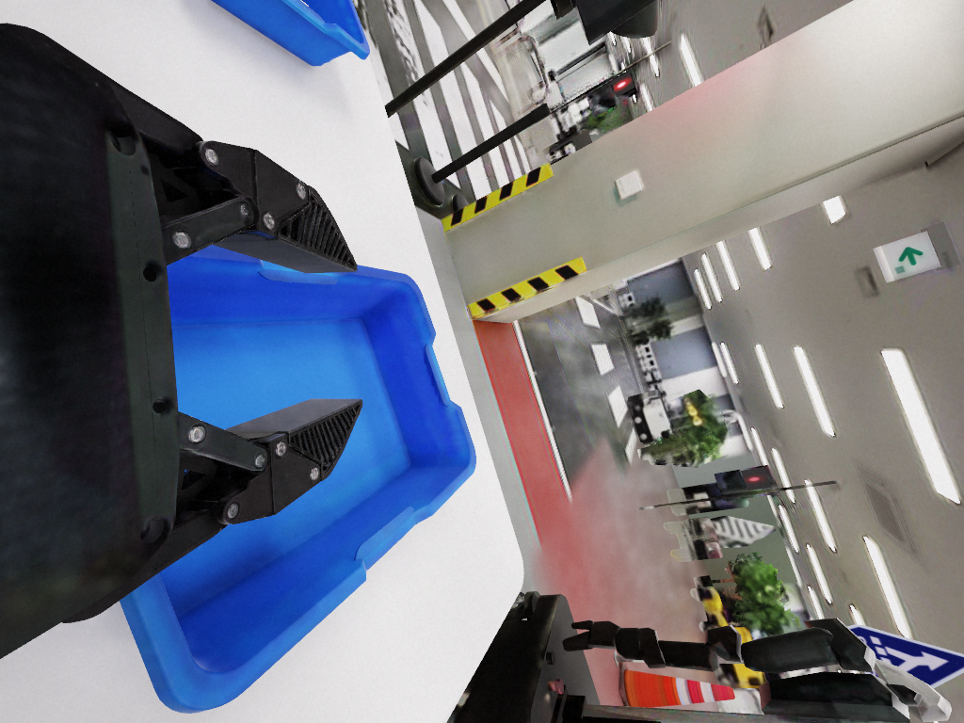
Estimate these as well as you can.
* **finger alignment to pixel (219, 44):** Left 226 millimetres, up 301 millimetres.
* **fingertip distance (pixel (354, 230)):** 369 millimetres.
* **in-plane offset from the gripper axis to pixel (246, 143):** Left 191 millimetres, up 194 millimetres.
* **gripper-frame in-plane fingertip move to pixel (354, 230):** Left 131 millimetres, up 137 millimetres.
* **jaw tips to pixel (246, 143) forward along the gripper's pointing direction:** 197 millimetres.
